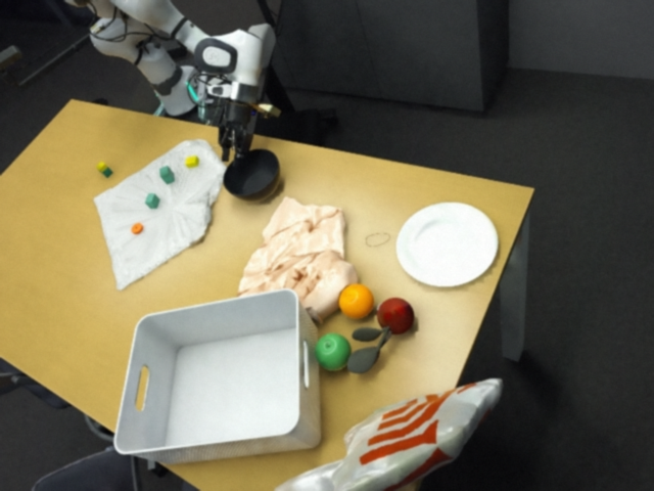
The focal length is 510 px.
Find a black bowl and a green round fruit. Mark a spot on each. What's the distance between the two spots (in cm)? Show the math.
Black bowl: at (246, 185), depth: about 149.1 cm
Green round fruit: at (334, 355), depth: about 104.5 cm
Offset across the image: about 47.3 cm
Depth offset = 149.1 - 104.5 = 44.6 cm
Total distance = sqrt(offset across the image^2 + depth offset^2) = sqrt(47.3^2 + 44.6^2) = 65.0 cm
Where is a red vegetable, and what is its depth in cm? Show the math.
Pixel: (389, 311)
Edge pixels: (347, 364), (408, 302)
Size in pixels = sqrt((408 - 347)^2 + (364 - 302)^2) = 87 px
Actual size: about 18.0 cm
Distance = focal length * actual size / size in pixels = 510 * 18.0 / 87 = 105.5 cm
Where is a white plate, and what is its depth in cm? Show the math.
Pixel: (447, 239)
Edge pixels: (396, 244), (497, 244)
Size in pixels = 497 - 396 = 101 px
Actual size: about 22.7 cm
Distance = focal length * actual size / size in pixels = 510 * 22.7 / 101 = 114.6 cm
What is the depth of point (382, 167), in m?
1.381
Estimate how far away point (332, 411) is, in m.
1.055
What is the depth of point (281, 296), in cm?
107.4
